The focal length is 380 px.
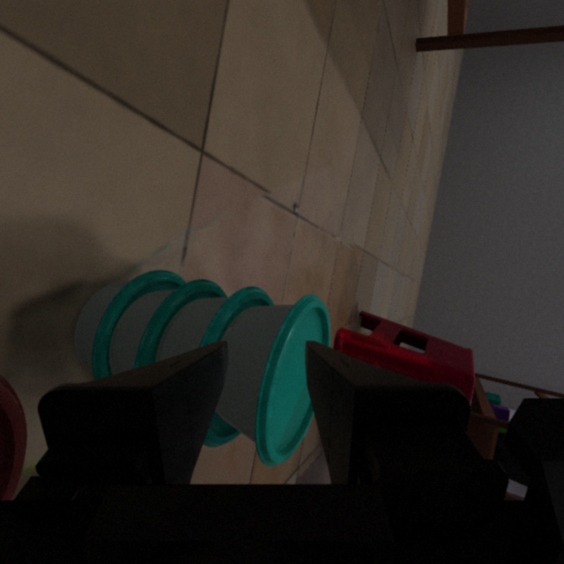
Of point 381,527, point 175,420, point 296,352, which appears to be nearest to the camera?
point 381,527

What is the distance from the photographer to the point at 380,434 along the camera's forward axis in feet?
0.294

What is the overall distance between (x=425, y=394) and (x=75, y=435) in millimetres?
88

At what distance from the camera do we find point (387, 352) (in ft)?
4.139

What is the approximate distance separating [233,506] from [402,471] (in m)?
0.035

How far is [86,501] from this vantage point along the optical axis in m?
0.078

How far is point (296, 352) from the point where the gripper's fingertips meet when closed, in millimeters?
149

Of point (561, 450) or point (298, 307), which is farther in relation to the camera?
point (298, 307)

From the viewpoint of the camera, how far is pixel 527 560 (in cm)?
7.4

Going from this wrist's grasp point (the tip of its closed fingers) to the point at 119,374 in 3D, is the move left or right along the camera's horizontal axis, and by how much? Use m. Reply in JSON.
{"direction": "left", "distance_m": 0.038}

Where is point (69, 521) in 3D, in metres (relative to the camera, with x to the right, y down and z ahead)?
(-0.049, 0.055, 0.087)

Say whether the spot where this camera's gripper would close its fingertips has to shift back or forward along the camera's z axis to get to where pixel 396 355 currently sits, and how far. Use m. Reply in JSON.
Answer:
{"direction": "forward", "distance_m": 1.087}

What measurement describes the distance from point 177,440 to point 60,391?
35 millimetres

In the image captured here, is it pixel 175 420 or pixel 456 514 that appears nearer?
pixel 456 514

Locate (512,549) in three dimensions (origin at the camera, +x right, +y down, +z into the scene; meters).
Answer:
(0.048, 0.055, 0.079)

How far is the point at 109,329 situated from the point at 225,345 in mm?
220

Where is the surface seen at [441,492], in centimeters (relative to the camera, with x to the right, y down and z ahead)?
(3.3, 4.3, 7.7)

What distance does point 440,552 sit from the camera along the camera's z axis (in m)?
0.080

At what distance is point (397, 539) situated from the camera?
0.269ft

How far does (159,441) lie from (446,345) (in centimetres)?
148.9

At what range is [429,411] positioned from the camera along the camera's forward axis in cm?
9.3

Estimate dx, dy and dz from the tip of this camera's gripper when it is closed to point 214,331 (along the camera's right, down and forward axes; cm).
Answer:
(-4.5, 0.9, 12.2)

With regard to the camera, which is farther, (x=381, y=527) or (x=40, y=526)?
(x=40, y=526)

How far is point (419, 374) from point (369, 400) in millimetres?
1251

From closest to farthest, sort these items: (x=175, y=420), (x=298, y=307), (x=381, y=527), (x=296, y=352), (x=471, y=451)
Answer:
1. (x=381, y=527)
2. (x=471, y=451)
3. (x=175, y=420)
4. (x=298, y=307)
5. (x=296, y=352)

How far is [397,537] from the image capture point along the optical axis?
8.3cm

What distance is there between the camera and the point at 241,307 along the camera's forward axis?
12.94 inches
